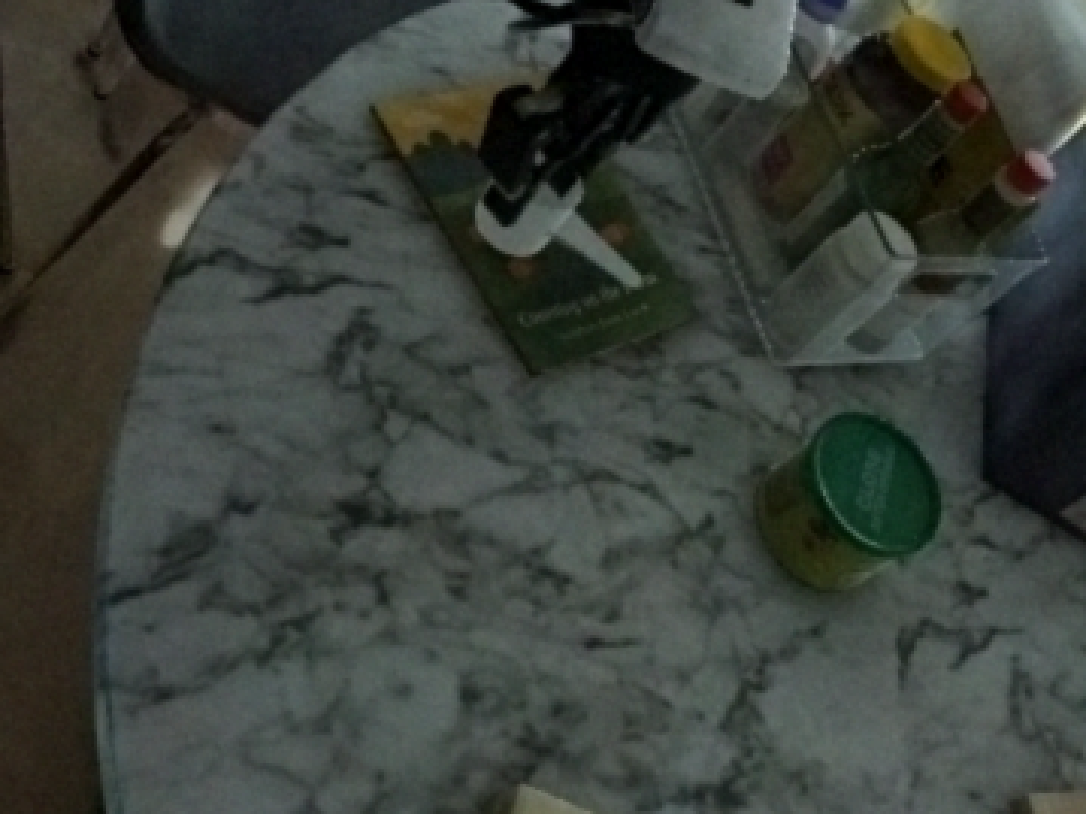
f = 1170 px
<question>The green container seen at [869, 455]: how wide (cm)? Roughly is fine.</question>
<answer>9</answer>
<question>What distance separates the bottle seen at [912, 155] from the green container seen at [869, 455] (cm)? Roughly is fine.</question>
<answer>19</answer>
